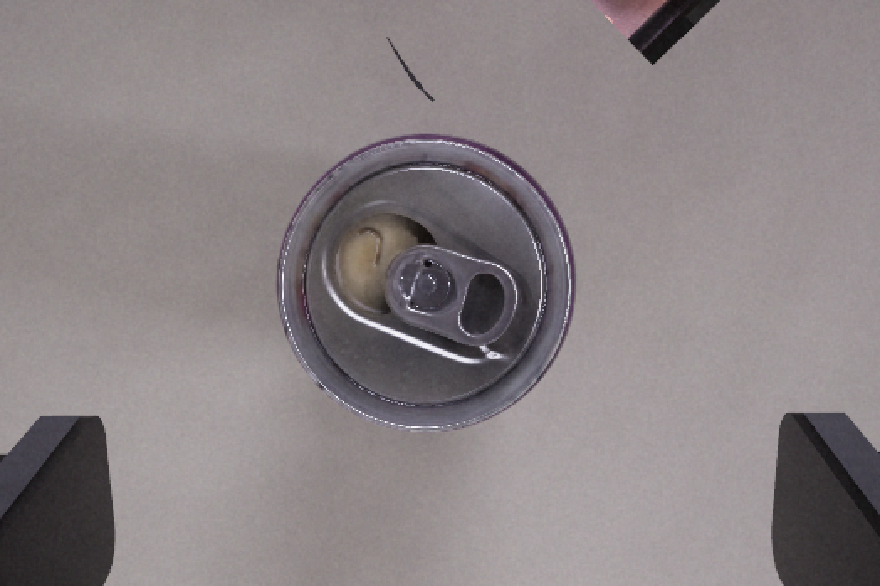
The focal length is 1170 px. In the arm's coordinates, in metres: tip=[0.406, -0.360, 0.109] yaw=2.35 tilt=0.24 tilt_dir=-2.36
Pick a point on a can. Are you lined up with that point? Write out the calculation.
Can: at (413, 341)
Where the gripper would land: (443, 398)
Offset right in the picture ≈ -0.006 m
Offset up in the picture ≈ 0.011 m
Picture right, in the arm's axes = (cos(yaw), sin(yaw)) = (cos(2.35), sin(2.35)) = (-0.703, 0.711)
Picture up, in the arm's axes = (-sin(yaw), cos(yaw)) = (-0.711, -0.703)
Move = offset right × picture right + offset up × picture up = -0.006 × (-0.703, 0.711) + 0.011 × (-0.711, -0.703) = (-0.004, -0.012) m
Goal = tip + move = (0.406, -0.360) + (-0.004, -0.012) = (0.402, -0.372) m
Length of the move = √((-0.004)² + (-0.012)²) = 0.013 m
Lined up (within 0.02 m)? 0.013 < 0.02, so yes
